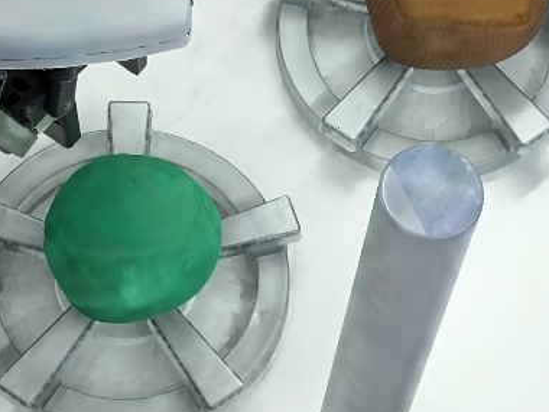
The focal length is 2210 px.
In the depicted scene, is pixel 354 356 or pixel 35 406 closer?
pixel 354 356

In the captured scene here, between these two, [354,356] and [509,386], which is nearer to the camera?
[354,356]

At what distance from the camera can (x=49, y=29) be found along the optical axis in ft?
1.954

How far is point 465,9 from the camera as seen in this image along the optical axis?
0.867m

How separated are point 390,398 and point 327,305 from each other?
280 millimetres

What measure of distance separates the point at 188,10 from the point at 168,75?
335 mm

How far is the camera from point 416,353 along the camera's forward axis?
0.586m

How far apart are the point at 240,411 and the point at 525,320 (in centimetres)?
12.2

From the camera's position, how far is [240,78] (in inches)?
36.82

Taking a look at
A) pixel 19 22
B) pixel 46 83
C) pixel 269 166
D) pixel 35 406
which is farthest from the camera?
pixel 269 166

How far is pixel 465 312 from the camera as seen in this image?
2.935 ft

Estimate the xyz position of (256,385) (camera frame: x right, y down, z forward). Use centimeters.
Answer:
(-0.7, 7.1, 87.8)

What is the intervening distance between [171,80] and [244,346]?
128 millimetres

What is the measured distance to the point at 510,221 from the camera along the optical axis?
2.993 feet

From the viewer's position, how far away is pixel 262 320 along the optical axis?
2.879 feet

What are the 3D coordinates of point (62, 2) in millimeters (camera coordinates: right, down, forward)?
(-57, -55, 596)

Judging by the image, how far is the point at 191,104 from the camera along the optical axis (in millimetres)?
929
